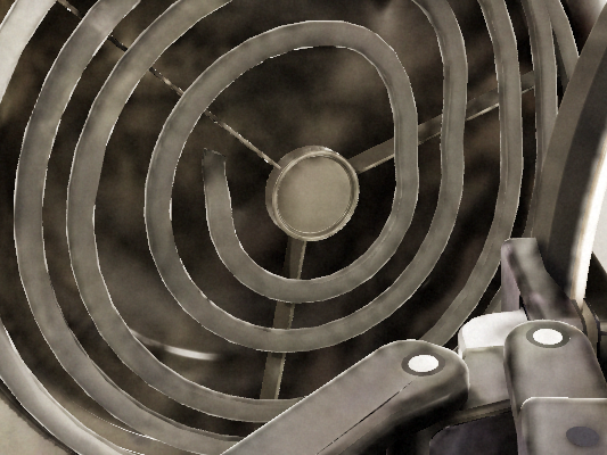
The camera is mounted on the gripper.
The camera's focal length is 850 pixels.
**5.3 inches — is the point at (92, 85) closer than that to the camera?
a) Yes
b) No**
b)

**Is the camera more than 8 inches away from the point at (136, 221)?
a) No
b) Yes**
b)

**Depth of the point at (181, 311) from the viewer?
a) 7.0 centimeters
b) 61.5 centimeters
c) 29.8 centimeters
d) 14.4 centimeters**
c)

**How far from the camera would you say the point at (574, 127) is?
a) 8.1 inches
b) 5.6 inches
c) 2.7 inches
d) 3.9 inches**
b)

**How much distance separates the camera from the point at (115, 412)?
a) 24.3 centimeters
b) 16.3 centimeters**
a)

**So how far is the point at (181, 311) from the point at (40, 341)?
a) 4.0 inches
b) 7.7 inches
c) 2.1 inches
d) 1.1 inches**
c)

